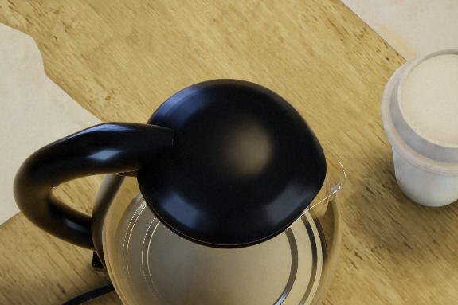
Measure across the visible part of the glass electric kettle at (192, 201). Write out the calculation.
Real span ≈ 21.1 cm
Edge pixels: (15, 201), (339, 201)
Span in the image = 339 - 15 = 324 px
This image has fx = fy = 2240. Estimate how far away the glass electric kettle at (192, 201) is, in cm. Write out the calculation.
Depth = focal length · real span / span in the image = 2240 · 21.1 / 324 = 145.9 cm
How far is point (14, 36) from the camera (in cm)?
165.2
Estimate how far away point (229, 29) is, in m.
1.658
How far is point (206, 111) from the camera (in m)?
1.375
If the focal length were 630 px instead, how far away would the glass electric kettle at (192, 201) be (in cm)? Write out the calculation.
Depth = focal length · real span / span in the image = 630 · 21.1 / 324 = 41.0 cm
